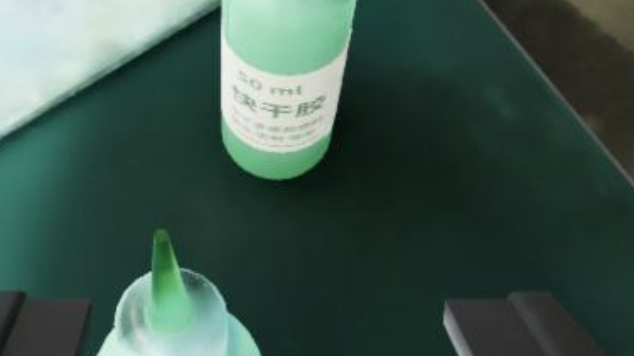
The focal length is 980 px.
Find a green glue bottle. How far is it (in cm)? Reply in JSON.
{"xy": [263, 117], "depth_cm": 27.7}
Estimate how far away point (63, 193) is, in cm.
30.9
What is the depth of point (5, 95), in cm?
32.3
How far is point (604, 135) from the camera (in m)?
0.511
